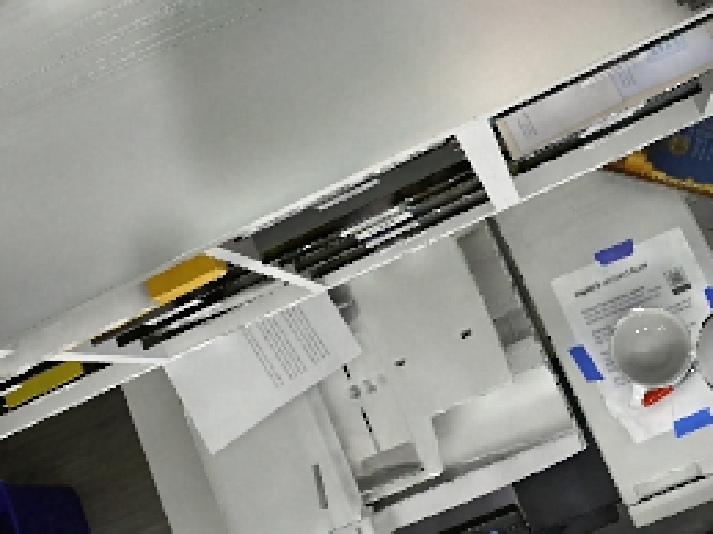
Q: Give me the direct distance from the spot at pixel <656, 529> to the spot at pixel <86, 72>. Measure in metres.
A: Approximately 1.99 metres.
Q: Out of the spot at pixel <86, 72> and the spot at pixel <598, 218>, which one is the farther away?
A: The spot at pixel <598, 218>.
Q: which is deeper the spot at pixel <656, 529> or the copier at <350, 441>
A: The spot at pixel <656, 529>.
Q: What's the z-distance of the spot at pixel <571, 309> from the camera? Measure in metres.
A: Approximately 1.57 metres.
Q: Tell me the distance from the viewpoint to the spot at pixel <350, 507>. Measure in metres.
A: Approximately 1.47 metres.
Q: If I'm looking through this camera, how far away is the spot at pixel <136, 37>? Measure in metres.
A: Approximately 0.91 metres.
